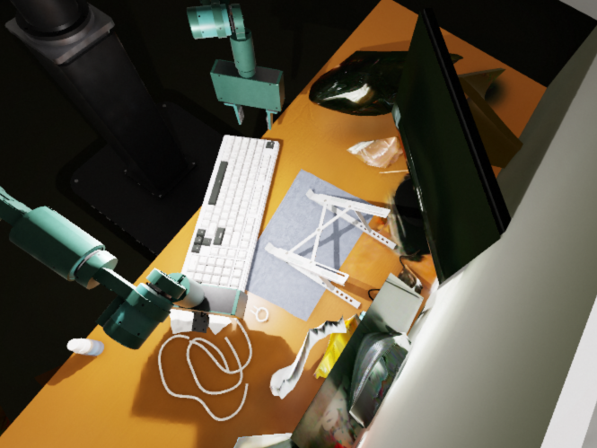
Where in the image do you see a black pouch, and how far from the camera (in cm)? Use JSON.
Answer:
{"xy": [376, 355], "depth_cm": 72.1}

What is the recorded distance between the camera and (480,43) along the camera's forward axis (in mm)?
2173

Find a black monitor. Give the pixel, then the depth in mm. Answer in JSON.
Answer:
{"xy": [459, 214], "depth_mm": 715}

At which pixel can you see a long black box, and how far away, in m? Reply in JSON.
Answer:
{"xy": [396, 309], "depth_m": 0.785}

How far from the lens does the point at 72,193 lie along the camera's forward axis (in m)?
1.898

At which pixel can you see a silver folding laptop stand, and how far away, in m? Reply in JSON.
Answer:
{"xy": [314, 272], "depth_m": 0.855}

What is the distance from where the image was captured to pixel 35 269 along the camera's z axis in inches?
70.03

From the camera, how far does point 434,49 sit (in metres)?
0.730

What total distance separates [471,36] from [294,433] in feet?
7.602

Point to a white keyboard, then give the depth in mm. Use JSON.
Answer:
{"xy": [233, 198], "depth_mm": 1008}

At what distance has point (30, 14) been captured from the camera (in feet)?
2.720

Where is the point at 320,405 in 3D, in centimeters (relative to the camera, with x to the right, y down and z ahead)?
(4.6, 32.2, 73.2)

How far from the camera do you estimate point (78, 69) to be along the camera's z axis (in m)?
0.922

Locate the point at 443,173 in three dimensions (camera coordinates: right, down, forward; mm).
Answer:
(290, -100, 763)

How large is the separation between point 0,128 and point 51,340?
103.2 centimetres

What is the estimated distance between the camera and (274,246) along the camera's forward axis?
38.74 inches

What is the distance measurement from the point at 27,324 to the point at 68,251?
1.390 meters

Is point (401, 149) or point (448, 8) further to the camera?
point (448, 8)

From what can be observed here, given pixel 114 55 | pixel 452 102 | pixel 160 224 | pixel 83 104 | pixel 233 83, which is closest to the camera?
pixel 452 102

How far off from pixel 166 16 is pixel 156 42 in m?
0.191

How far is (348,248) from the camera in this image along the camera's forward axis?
0.974 m

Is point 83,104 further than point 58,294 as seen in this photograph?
No
